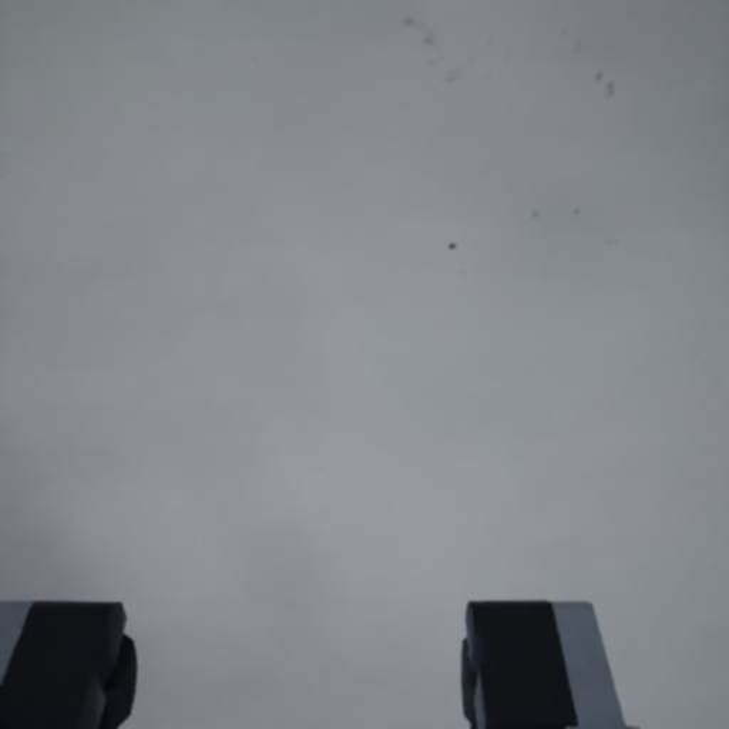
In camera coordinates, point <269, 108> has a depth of 0.150m.
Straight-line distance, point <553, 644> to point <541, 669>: 0.004m.
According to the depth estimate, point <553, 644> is 0.095m from the camera.
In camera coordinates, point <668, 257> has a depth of 0.168m.
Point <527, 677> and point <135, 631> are 0.183m apart.
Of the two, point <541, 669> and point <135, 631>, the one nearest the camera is point <541, 669>.
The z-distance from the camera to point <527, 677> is 0.091m.
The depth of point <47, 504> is 0.214m.
